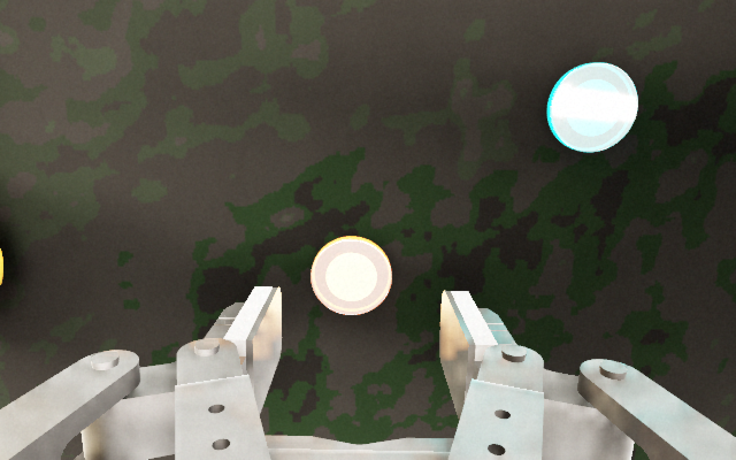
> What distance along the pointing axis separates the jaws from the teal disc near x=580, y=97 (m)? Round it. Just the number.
0.04
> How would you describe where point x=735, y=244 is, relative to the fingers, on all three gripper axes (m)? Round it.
right: 0.14, up: 0.01, forward: 0.05
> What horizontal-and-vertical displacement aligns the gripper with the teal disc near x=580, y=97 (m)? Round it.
right: 0.07, up: 0.06
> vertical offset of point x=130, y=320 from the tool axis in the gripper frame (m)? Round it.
down: 0.02
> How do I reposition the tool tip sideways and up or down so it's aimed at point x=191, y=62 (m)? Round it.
left: 0.06, up: 0.07
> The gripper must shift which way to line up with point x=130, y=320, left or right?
left
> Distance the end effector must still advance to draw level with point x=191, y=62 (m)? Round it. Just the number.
0.04
